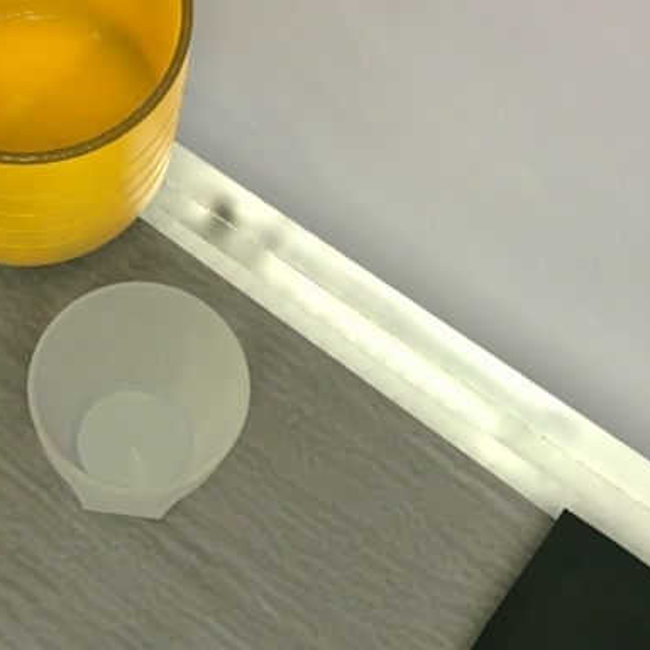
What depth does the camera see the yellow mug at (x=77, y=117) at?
Approximately 606 mm.

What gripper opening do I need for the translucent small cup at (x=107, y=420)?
Just about 57 mm.

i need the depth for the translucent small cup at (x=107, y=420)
It's 564 mm away.

